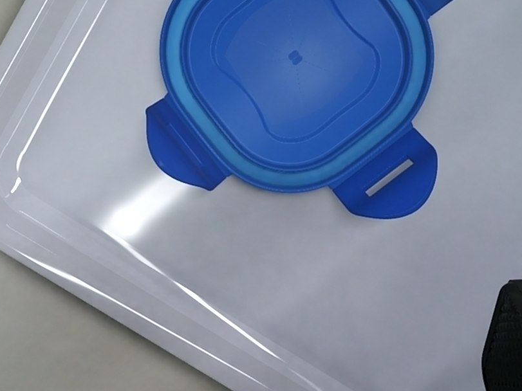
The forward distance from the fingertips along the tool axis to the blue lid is 13 cm.
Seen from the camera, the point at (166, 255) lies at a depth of 27 cm.
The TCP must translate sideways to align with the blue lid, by 3 cm right.
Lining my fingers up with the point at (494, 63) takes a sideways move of 9 cm right.
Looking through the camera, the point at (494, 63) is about 25 cm away.
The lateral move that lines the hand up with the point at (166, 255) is 2 cm left.
